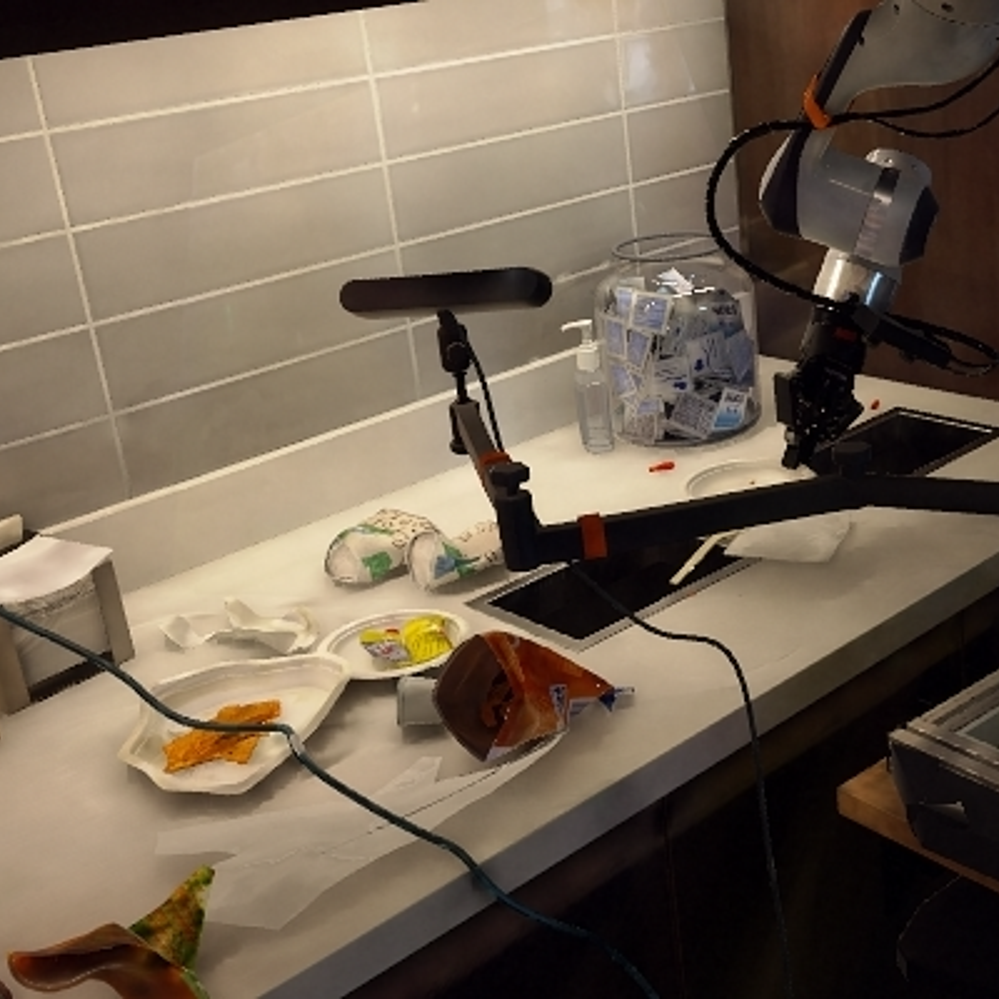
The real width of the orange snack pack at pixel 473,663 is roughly 0.12 m.
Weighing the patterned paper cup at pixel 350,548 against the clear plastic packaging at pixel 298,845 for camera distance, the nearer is the clear plastic packaging.
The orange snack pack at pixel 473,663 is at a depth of 1.34 m.
